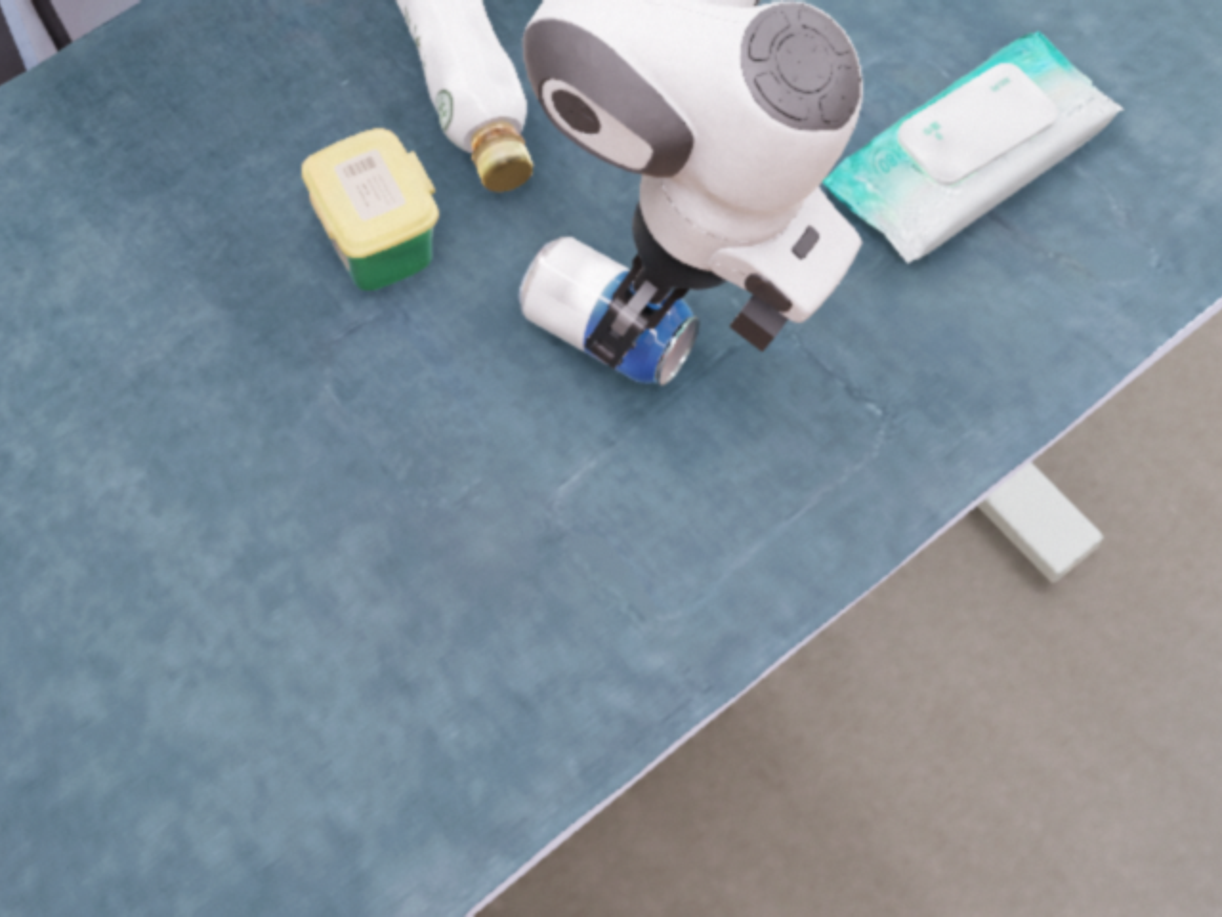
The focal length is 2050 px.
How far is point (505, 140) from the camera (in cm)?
144.2
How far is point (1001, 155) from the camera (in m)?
1.45
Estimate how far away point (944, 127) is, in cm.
145.2
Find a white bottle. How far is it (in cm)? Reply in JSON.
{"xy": [466, 79], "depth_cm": 144.7}
